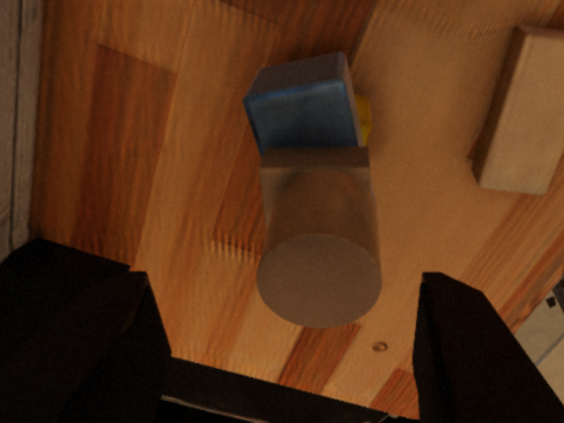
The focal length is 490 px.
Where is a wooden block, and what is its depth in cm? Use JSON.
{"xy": [282, 168], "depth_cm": 13.1}
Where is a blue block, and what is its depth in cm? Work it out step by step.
Position in the image: (280, 111)
Endpoints: (248, 119), (354, 98)
Span in the image = sqrt((354 - 248)**2 + (119 - 98)**2) = 108 px
Physical span ~ 3.3 cm
Distance from the camera = focal length * physical span / span in the image = 490 * 3.3 / 108 = 15.0 cm
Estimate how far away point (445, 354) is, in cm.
7.7
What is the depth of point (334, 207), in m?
0.115
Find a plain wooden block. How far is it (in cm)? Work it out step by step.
Position in the image: (534, 131)
Endpoints: (512, 191), (561, 30)
Span in the image = sqrt((561 - 512)**2 + (191 - 30)**2) = 168 px
Physical span ~ 6.2 cm
Distance from the camera = focal length * physical span / span in the image = 490 * 6.2 / 168 = 18.1 cm
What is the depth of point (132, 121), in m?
0.202
